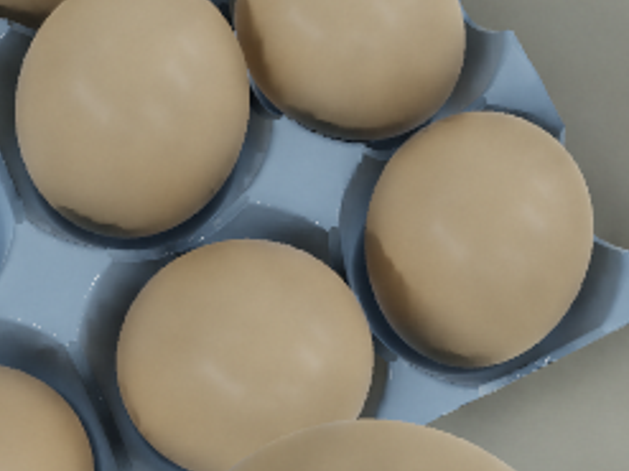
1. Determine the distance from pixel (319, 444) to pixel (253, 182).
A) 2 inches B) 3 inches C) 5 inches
C) 5 inches
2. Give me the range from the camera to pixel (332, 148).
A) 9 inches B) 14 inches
A) 9 inches
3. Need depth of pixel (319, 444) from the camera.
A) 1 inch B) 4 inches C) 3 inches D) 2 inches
B) 4 inches
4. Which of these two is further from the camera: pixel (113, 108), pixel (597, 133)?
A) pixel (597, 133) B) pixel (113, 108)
A) pixel (597, 133)
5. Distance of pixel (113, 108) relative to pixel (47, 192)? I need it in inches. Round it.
1 inch
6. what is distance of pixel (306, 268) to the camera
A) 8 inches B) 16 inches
A) 8 inches
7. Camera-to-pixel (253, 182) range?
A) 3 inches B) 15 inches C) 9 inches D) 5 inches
C) 9 inches
